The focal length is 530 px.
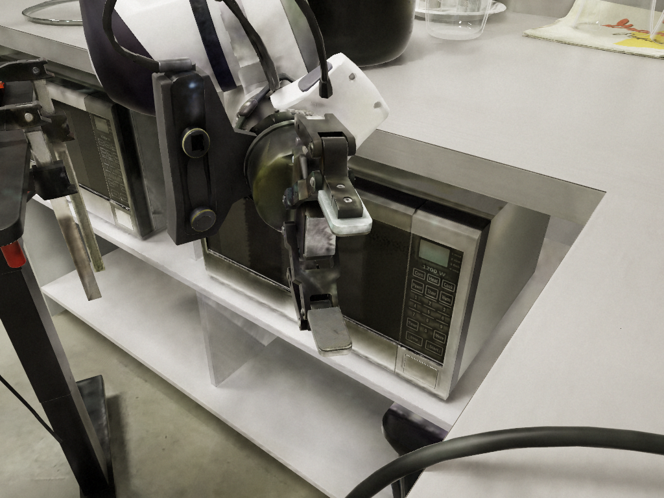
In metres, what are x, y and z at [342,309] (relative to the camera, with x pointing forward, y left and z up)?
(0.830, -0.016, -0.096)

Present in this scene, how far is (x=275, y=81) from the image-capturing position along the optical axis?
0.41 metres

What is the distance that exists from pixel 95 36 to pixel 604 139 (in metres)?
0.49

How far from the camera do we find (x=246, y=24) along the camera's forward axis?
351 mm

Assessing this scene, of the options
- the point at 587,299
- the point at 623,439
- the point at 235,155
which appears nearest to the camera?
the point at 623,439

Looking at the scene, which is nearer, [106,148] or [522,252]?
[522,252]

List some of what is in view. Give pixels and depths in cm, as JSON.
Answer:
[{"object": "patterned towel", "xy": [618, 45], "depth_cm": 89.1}]

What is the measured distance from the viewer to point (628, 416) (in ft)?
0.85

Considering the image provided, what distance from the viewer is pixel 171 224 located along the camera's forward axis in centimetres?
41.3

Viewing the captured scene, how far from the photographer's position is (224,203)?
0.42m

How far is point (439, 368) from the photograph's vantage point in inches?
29.64

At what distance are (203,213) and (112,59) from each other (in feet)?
0.44

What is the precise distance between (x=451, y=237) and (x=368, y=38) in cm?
31.1

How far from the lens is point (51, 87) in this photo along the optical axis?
42.01 inches

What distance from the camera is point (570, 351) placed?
0.970 ft

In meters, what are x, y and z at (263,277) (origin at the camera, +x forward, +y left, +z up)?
(0.913, 0.119, -0.050)

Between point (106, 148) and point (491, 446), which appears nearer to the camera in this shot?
point (491, 446)

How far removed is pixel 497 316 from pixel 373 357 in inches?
9.09
